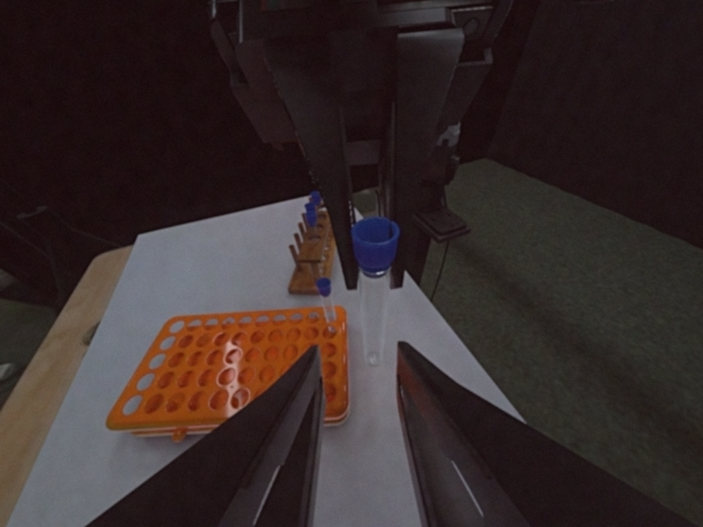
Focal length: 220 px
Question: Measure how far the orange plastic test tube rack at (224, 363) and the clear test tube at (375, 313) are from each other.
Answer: 23.4 cm

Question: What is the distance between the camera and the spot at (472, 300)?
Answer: 101.1 cm

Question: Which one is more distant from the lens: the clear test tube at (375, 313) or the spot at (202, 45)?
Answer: the spot at (202, 45)

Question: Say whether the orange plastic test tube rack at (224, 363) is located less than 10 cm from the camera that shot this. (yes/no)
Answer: no

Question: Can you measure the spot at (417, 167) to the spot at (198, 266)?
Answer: 48.5 cm

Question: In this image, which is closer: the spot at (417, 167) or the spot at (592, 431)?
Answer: the spot at (417, 167)

